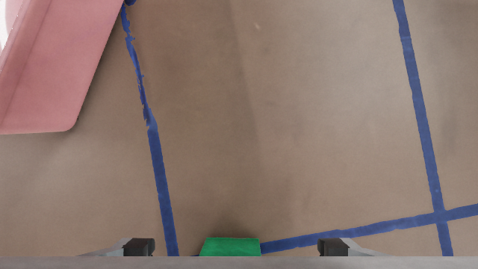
In this wrist-cam shot, is the point at [293, 214] right of the fingers? Answer yes or no.
yes
How far across, left or right, is the point at [204, 54] from the jaws?
30 mm to the left
you're the gripper. is the point at [187, 87] less than 110 mm from your fingertips? Answer yes or no.
no
how far forward must the claw go to be level with the point at [204, 54]
114 mm
How far past the fingertips, in the pointing direction, is the point at [293, 214]?
114 mm
